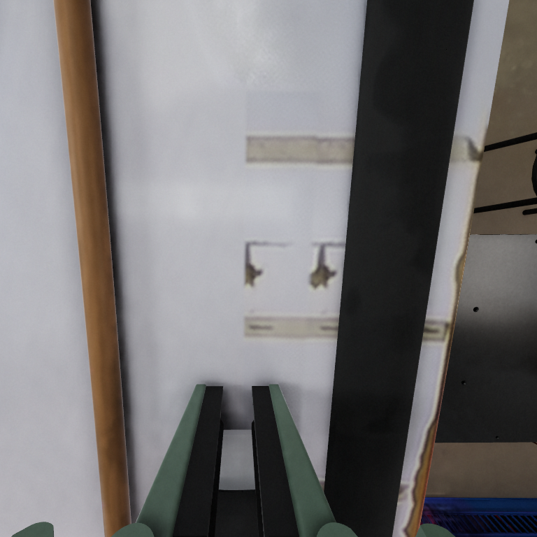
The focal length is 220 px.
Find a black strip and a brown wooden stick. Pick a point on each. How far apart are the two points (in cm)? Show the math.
Black strip: pixel (377, 298), depth: about 9.1 cm
Brown wooden stick: pixel (105, 389), depth: about 8.9 cm
Offset in the image plane: about 11.8 cm
Depth offset = 9.1 - 8.9 = 0.2 cm
Total distance = sqrt(offset in the image plane^2 + depth offset^2) = sqrt(11.8^2 + 0.2^2) = 11.8 cm
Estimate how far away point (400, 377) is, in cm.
9.7
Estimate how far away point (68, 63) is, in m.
0.07
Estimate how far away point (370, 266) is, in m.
0.09
